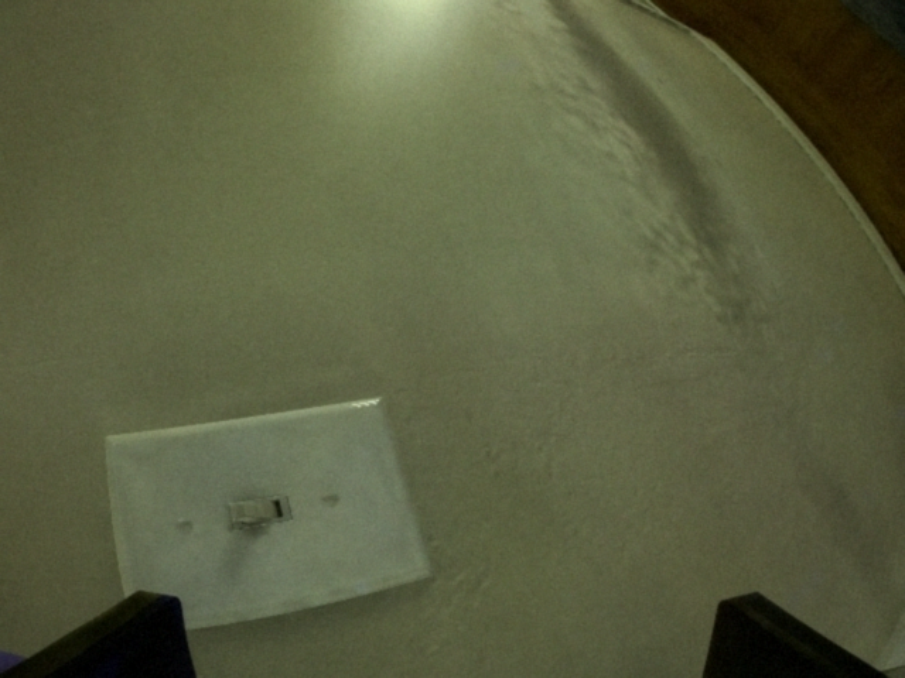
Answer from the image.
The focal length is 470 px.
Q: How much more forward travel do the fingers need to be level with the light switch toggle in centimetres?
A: ~8.6 centimeters
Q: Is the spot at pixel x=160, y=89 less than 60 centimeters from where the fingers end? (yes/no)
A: yes
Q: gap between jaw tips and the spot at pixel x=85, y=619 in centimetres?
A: ~15.8 centimeters
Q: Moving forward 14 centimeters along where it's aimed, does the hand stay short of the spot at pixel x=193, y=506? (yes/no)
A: no
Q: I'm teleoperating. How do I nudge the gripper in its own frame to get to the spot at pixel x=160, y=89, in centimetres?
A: left by 21.4 centimeters, up by 25.4 centimeters and forward by 17.1 centimeters
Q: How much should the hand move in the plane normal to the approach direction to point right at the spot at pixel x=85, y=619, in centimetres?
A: left by 14.0 centimeters and down by 5.0 centimeters
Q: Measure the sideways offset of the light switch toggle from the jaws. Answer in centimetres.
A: left by 7.3 centimeters
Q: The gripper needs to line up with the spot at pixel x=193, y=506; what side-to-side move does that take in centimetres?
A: left by 10.0 centimeters
